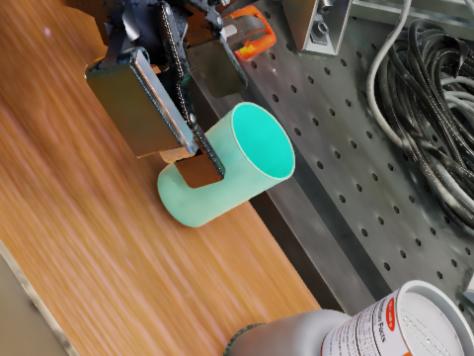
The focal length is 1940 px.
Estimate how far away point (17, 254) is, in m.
0.972
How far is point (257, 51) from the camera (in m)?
1.211
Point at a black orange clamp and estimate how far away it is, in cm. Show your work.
Position in the image: (250, 29)
Edges: (236, 11), (258, 54)
Span in pixels = √((258 - 236)² + (54 - 11)²) = 48 px
Actual span ≈ 3.0 cm
Depth = focal length × actual span / span in pixels = 1940 × 3.0 / 48 = 121.2 cm
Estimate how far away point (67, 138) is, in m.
1.049
